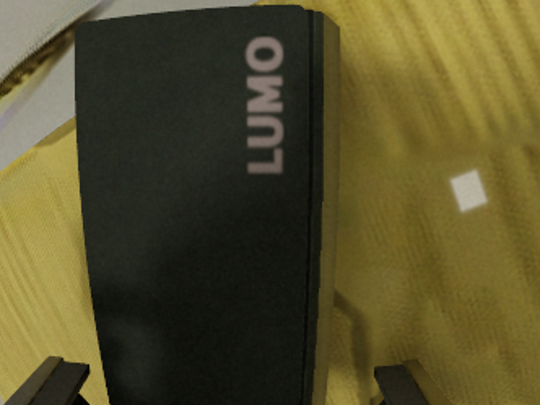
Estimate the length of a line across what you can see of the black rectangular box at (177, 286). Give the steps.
Actual size ≈ 5.5 cm
Edges: (89, 286), (334, 286)
Size in the image = 334 − 89 = 245 px
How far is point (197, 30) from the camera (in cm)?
8.0
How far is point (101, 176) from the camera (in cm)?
8.8
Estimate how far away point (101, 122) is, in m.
0.086
